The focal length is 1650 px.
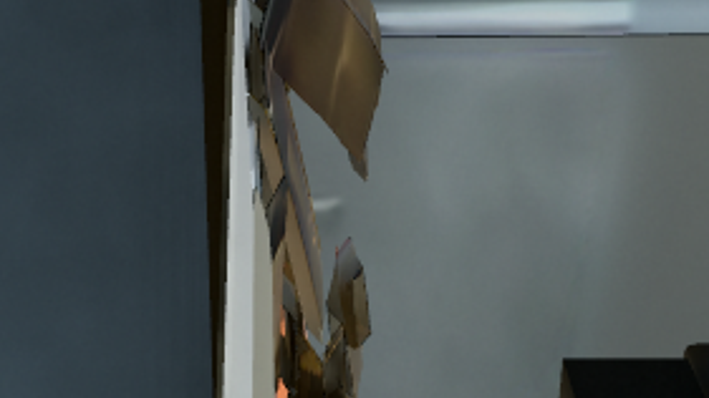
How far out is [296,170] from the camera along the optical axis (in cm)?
42.3

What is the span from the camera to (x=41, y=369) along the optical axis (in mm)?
126

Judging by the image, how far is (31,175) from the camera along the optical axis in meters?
0.116

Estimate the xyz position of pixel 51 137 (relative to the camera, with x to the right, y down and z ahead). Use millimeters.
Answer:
(-21, -4, 115)

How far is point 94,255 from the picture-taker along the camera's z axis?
120 mm

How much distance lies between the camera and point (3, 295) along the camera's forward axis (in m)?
0.122

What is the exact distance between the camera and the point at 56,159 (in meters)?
0.116

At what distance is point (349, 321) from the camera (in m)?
0.550

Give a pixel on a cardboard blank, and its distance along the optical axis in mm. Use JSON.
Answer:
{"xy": [253, 343], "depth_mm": 181}

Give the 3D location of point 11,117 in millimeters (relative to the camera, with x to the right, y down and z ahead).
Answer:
(-24, -6, 114)

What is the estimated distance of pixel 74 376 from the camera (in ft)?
0.414
